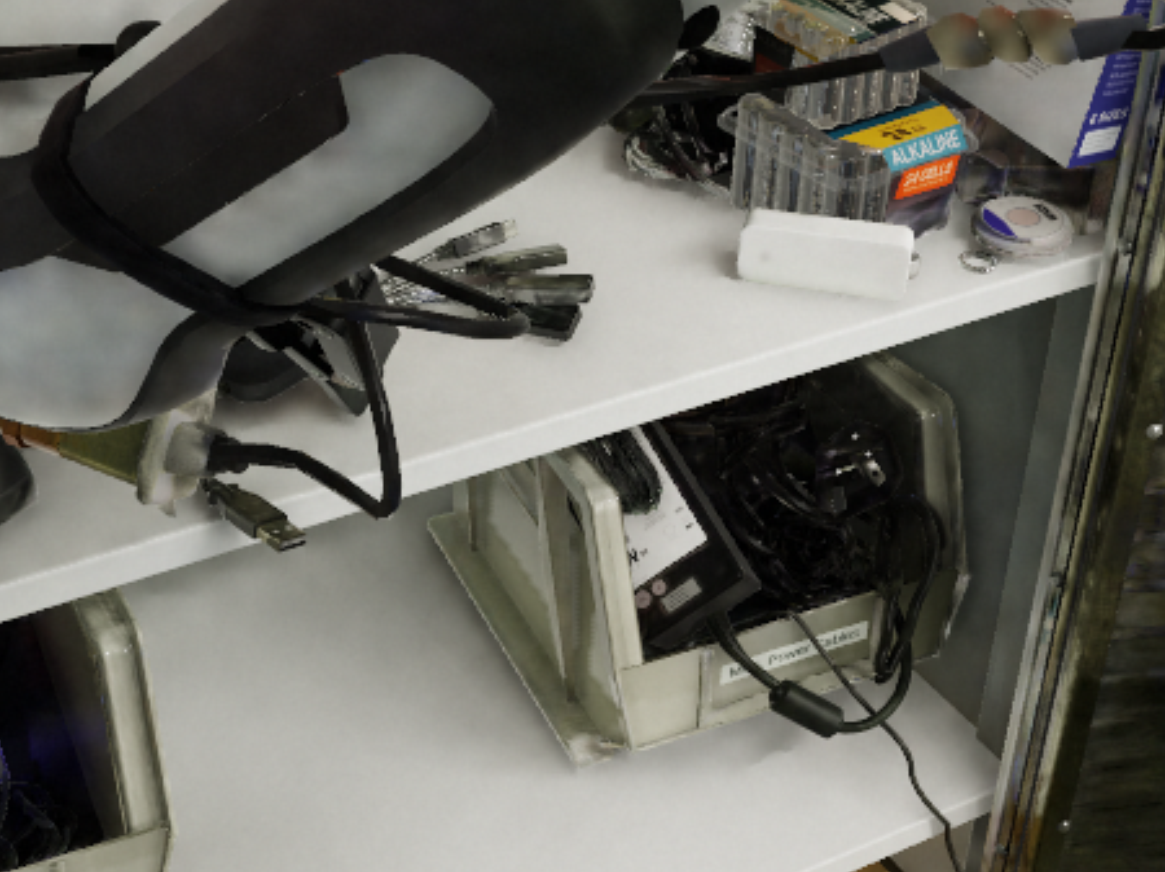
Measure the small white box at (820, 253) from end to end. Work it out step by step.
Physical size ≈ 6.8 cm
Edges: (740, 243), (908, 264)
Apparent size = √((908 - 740)² + (264 - 243)²) = 169 px
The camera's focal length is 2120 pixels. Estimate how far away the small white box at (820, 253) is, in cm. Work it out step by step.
Distance from the camera = focal length × physical size / apparent size = 2120 × 6.8 / 169 = 85.3 cm
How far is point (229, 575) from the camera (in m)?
1.22
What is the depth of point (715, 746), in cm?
111.0
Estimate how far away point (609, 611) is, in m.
1.00
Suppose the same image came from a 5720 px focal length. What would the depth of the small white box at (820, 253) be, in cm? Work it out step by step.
Distance from the camera = focal length × physical size / apparent size = 5720 × 6.8 / 169 = 230.2 cm
